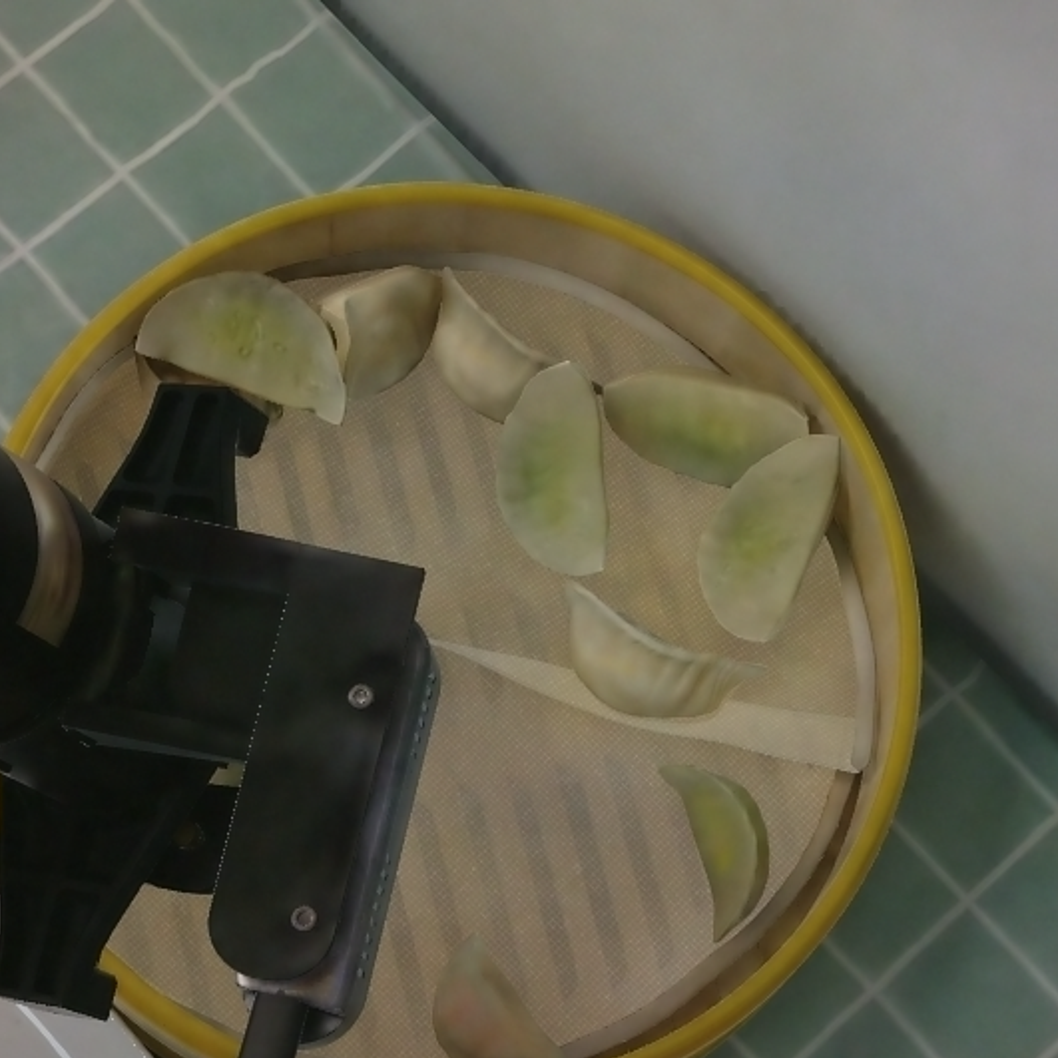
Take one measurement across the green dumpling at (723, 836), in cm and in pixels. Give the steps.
Actual size ≈ 4.2 cm
Edges: (702, 769), (749, 914)
Size in pixels = √((749 − 702)² + (914 − 769)²) = 152 px
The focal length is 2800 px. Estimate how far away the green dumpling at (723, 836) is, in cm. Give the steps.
Depth = focal length × actual size ÷ size in pixels = 2800 × 4.2 ÷ 152 = 77.4 cm
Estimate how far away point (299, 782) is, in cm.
54.6
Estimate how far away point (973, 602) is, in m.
0.827
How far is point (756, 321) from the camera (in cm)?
77.7
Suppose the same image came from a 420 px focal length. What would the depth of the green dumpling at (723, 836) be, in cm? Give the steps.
Depth = focal length × actual size ÷ size in pixels = 420 × 4.2 ÷ 152 = 11.6 cm
